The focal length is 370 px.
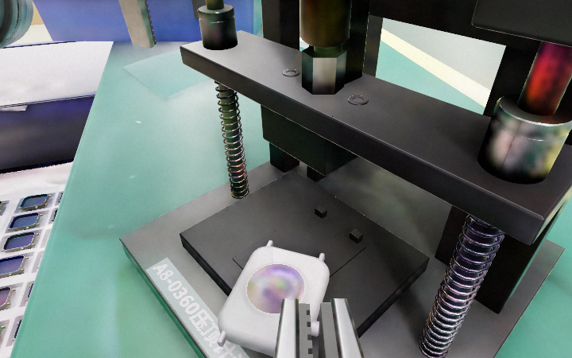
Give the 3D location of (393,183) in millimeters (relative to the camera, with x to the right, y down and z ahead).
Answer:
(71, 3, 240)

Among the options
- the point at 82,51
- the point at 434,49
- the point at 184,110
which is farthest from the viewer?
the point at 82,51

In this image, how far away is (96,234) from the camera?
0.237 metres

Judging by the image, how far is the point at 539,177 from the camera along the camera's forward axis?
0.087 meters

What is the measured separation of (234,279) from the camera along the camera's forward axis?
171 mm

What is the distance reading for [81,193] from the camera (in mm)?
270

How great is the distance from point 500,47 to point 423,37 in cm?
10.4

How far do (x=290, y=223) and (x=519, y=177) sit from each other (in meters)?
0.125

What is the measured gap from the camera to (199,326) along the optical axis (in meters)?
0.164

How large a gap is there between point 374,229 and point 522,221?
0.367 ft

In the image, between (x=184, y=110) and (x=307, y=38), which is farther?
(x=184, y=110)

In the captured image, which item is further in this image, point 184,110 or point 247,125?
point 184,110

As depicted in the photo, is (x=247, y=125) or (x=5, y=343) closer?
(x=247, y=125)

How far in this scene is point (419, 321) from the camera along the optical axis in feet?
0.533

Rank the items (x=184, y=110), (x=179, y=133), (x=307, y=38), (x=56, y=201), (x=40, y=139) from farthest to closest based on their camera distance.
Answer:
(x=40, y=139)
(x=56, y=201)
(x=184, y=110)
(x=179, y=133)
(x=307, y=38)

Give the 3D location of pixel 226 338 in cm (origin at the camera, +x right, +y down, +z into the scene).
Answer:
(-2.3, 6.2, 14.4)

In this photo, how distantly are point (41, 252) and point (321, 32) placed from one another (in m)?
0.719

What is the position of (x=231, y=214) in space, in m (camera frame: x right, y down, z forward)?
(-0.030, 0.020, 0.205)

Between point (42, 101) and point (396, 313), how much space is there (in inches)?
34.20

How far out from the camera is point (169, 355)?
174mm

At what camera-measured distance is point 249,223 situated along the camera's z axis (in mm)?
199

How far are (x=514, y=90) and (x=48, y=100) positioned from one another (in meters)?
0.892

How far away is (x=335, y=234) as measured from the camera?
191 mm
